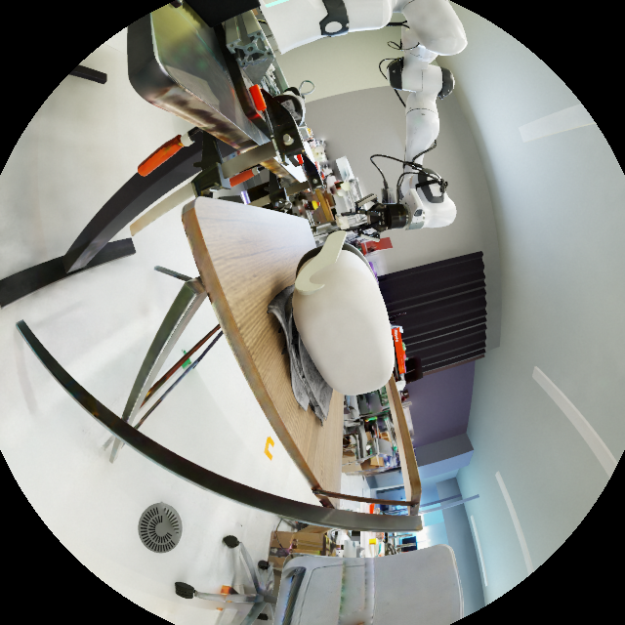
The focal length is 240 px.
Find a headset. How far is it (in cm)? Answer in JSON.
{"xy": [327, 309], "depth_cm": 21.8}
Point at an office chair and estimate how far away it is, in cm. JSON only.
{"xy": [314, 571], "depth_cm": 48.6}
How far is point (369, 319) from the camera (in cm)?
22.3
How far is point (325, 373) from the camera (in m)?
0.274
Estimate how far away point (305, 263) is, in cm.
28.1
